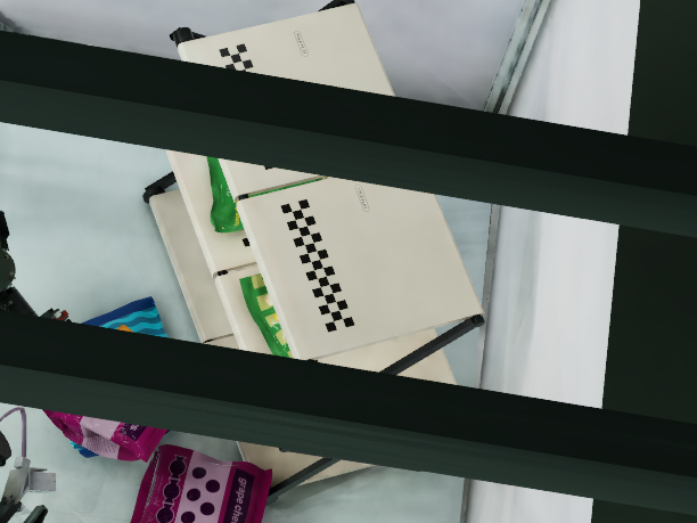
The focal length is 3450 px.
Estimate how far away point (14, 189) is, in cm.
478.5
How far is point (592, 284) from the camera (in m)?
3.90
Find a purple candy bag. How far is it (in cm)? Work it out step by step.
Pixel: (202, 492)
Opposite edges: (139, 490), (261, 518)
Span in pixels = sqrt((261 - 139)^2 + (518 - 490)^2) = 125 px
Real span: about 16.8 cm
Distance from the camera = focal length * real span / span in pixels = 3450 * 16.8 / 125 = 463.7 cm
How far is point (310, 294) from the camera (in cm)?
426.4
